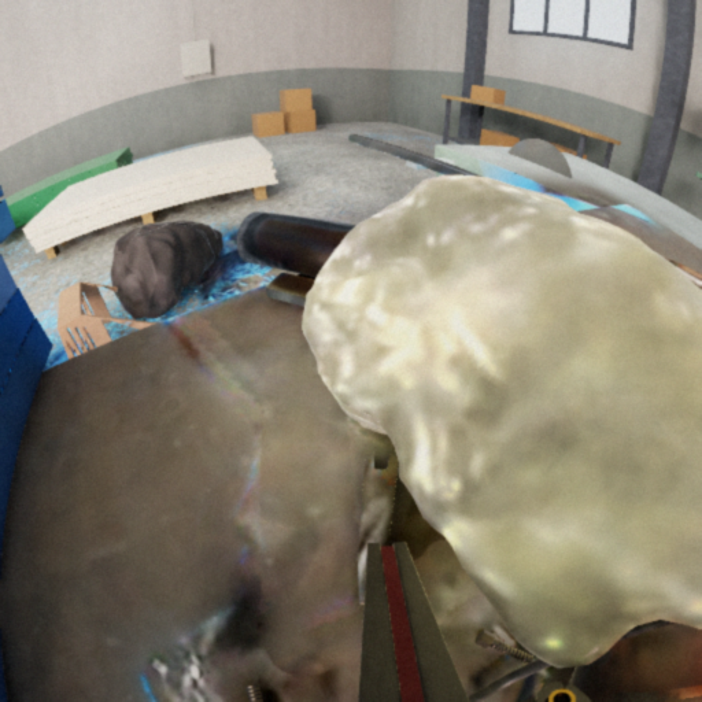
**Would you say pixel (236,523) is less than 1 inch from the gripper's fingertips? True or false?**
false

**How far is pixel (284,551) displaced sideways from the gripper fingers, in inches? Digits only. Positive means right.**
-1.6

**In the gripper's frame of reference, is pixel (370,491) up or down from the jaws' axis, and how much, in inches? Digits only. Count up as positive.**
0.7

